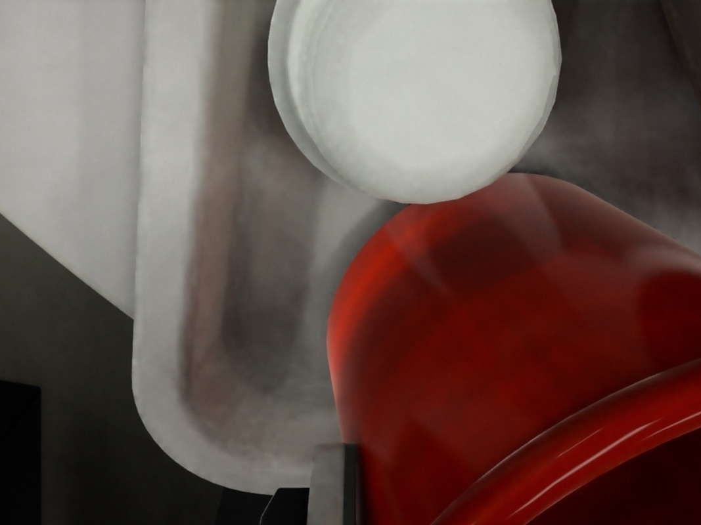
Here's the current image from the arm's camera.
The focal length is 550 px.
Distance of the spot at pixel (x=357, y=305) from the lens? No need to be exact. Write numbers in words. Eleven centimetres.
What's the distance to the spot at pixel (x=264, y=84) from the camera position? No need to be exact. Write numbers in words. Twelve centimetres.
What's the distance to the spot at pixel (x=527, y=15) from the camera position? No need to be exact. Write numbers in words. Five centimetres.
What's the camera depth reading for the spot at pixel (x=399, y=214)? No need to be exact. Write numbers in words. Twelve centimetres.
What's the camera's distance to the spot at pixel (x=64, y=58)? No need to be exact. Write numbers in words. Thirteen centimetres.
What's the straight distance from the spot at pixel (x=264, y=84) over to the spot at pixel (x=33, y=188)? No need to be exact. Write numbers in words. Seven centimetres.
